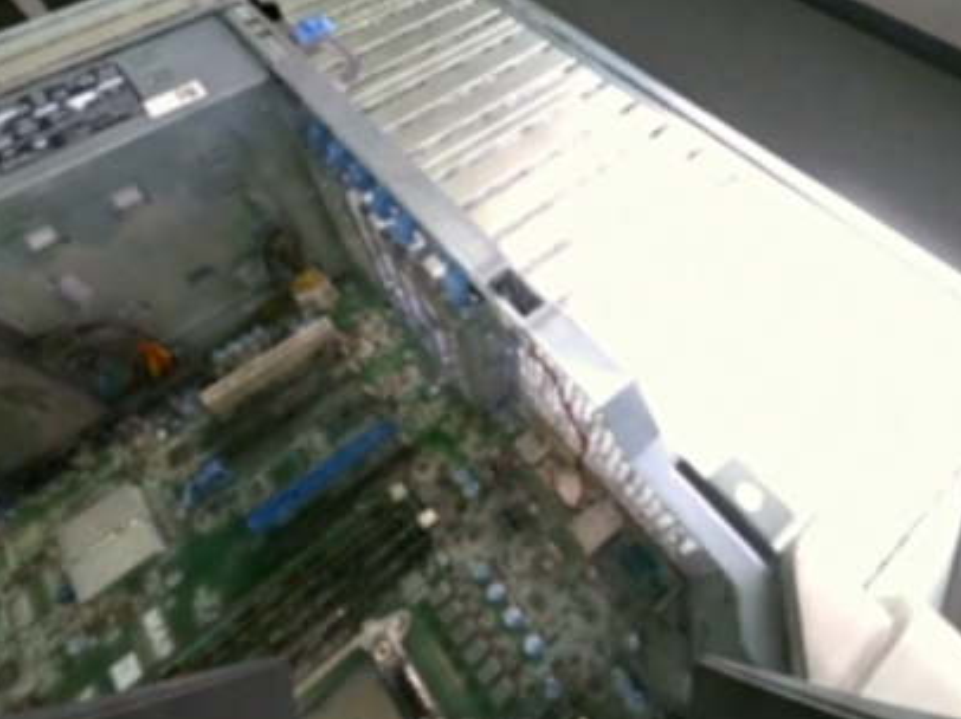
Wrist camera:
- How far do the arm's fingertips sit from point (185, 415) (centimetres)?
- about 30.2 centimetres
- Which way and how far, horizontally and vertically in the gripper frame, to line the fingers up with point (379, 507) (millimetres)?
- left by 66 millimetres / down by 86 millimetres
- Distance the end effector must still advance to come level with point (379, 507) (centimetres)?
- about 16.9 centimetres
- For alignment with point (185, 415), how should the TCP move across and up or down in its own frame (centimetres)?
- left by 19.4 centimetres / down by 6.1 centimetres
